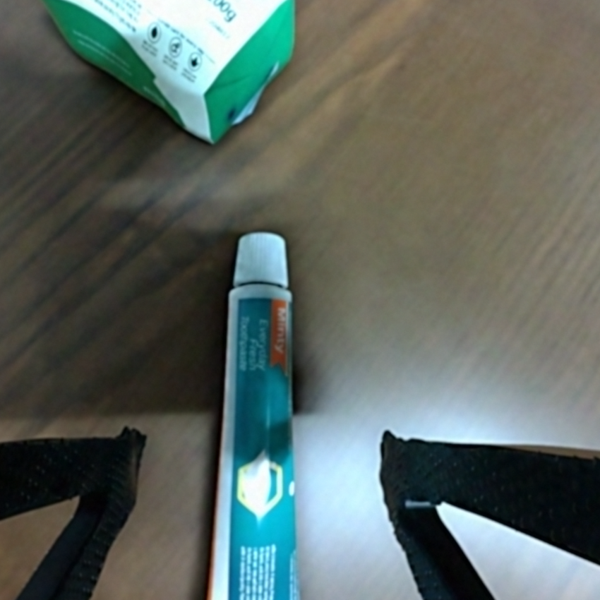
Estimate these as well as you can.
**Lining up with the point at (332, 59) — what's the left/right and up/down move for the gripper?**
Right: 32mm / up: 154mm

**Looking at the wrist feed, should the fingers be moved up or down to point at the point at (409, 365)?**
Up

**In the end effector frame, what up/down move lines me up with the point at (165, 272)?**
Up: 56mm

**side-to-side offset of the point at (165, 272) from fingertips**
Left: 38mm

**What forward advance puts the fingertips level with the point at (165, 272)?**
35mm

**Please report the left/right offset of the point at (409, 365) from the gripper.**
Right: 56mm

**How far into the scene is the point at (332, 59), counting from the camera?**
121mm

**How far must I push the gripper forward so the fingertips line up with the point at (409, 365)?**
31mm

